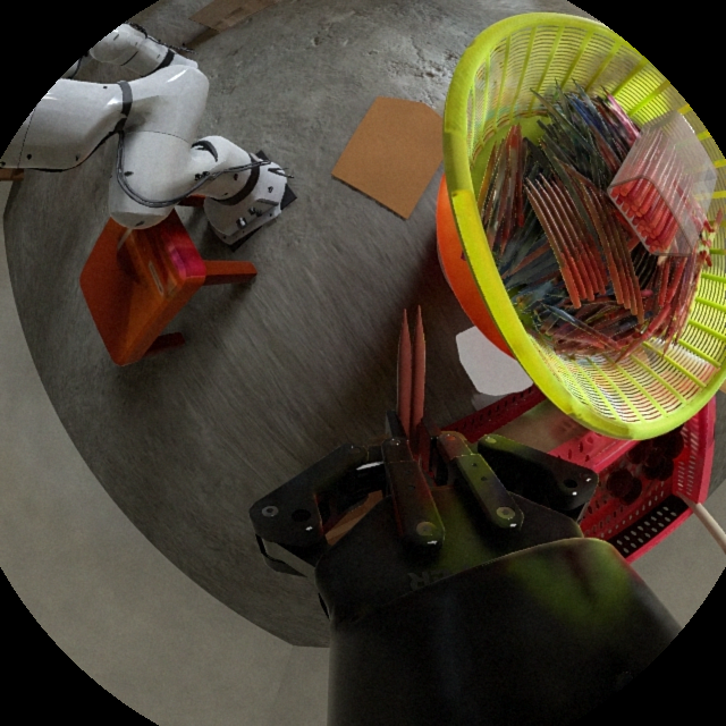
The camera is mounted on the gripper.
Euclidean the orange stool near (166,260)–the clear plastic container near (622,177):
63 centimetres
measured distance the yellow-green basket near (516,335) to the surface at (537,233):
17 centimetres
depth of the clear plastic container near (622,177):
15 centimetres
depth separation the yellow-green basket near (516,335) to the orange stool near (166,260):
23 centimetres
